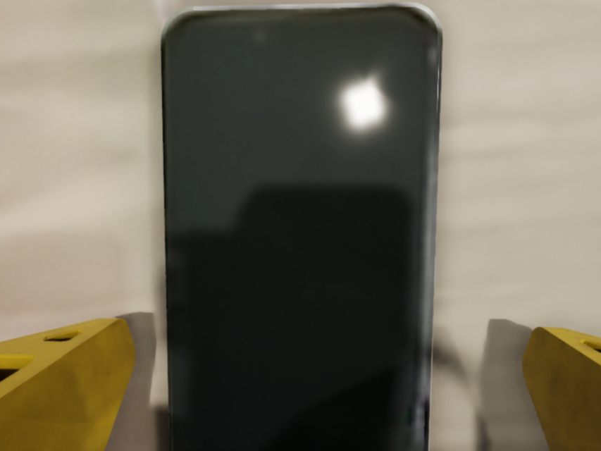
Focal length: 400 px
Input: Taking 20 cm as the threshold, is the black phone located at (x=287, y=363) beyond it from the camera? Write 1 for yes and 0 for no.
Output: 0
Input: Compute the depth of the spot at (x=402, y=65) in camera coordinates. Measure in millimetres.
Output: I'd say 96 mm.
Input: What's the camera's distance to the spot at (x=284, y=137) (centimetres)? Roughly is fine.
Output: Somewhere near 10 cm.
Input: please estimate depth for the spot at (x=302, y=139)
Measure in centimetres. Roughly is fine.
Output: Roughly 10 cm.
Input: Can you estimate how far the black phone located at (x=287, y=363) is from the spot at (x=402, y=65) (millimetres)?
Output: ~80 mm
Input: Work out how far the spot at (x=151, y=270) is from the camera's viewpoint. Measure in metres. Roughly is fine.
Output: Looks like 0.11 m.
